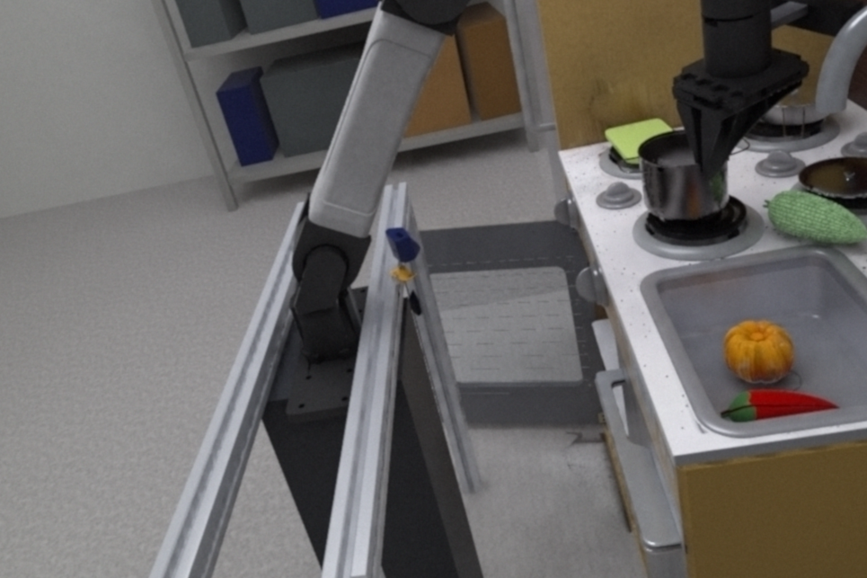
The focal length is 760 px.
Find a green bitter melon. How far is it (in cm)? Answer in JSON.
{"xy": [789, 215], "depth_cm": 72.2}
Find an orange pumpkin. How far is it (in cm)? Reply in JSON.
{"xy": [751, 348], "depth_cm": 64.8}
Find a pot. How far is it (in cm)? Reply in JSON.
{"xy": [681, 177], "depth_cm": 73.1}
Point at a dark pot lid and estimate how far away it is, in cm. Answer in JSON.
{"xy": [858, 183], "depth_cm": 76.0}
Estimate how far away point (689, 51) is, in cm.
99.3
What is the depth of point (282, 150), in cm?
250.6
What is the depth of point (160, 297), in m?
2.06
